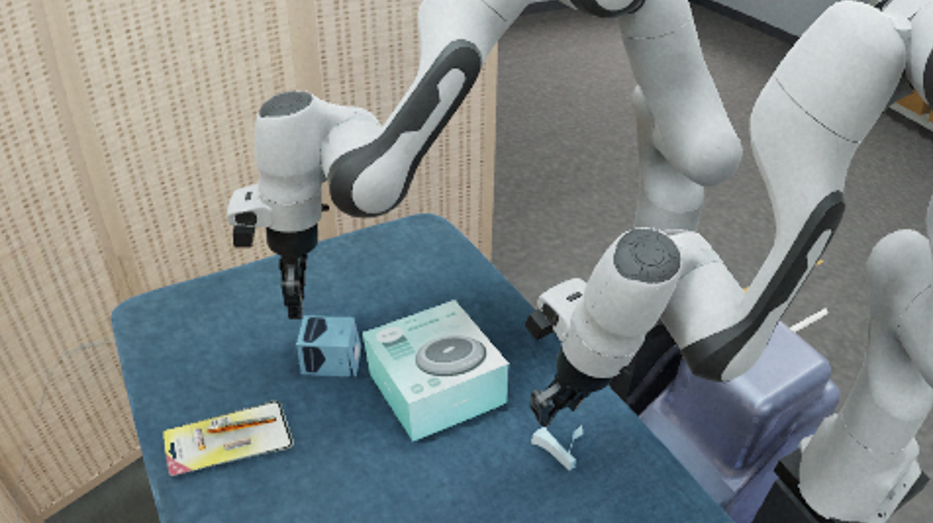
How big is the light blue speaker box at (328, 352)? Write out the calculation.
True span: about 9.5 cm
Edges: (328, 317), (328, 376)
Span in pixels = 376 - 317 = 59 px
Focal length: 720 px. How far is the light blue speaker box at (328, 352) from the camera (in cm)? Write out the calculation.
Distance from the camera = focal length * true span / span in pixels = 720 * 9.5 / 59 = 115.9 cm
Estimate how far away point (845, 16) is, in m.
0.536
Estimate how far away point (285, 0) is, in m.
1.520
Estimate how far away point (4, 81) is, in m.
1.179
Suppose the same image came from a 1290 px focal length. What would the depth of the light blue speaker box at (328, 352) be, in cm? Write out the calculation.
Distance from the camera = focal length * true span / span in pixels = 1290 * 9.5 / 59 = 207.7 cm
